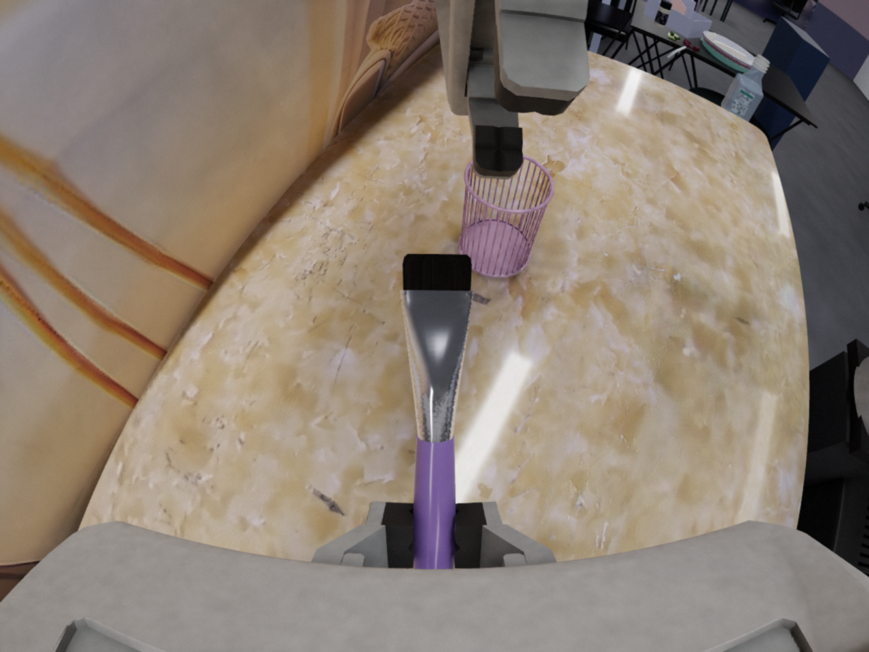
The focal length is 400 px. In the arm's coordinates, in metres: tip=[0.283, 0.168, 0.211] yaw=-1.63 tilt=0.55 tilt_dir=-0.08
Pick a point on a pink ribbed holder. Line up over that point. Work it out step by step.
Pink ribbed holder: pixel (481, 240)
Spot straight below the gripper: (431, 513)
Error right in the picture ≈ 0.052 m
Error up in the picture ≈ 0.268 m
Picture right, in the arm's axes = (cos(yaw), sin(yaw)) = (cos(-1.63), sin(-1.63)) = (-0.059, -0.998)
Picture up, in the arm's axes = (-sin(yaw), cos(yaw)) = (0.998, -0.059)
Move = error right * picture right + error up * picture up = 0.052 * (-0.059, -0.998) + 0.268 * (0.998, -0.059) = (0.264, -0.068) m
Target = tip + move = (0.283, 0.168) + (0.264, -0.068) = (0.547, 0.100) m
Distance to move = sqrt(0.264^2 + (-0.068)^2) = 0.273 m
Lined up to begin with (within 0.02 m)? 0.273 >= 0.02, so no
